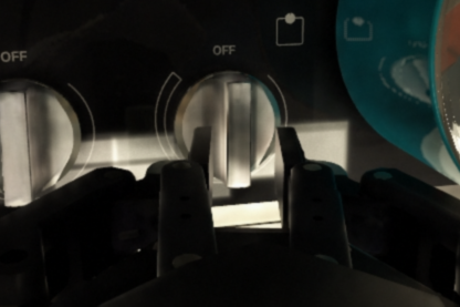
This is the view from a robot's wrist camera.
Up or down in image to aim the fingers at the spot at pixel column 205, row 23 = up
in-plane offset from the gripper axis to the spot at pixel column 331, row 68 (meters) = right 0.035, then up 0.024
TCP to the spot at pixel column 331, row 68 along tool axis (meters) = 0.031
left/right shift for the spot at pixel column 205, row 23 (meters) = left 0.014
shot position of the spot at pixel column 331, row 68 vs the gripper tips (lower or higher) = higher
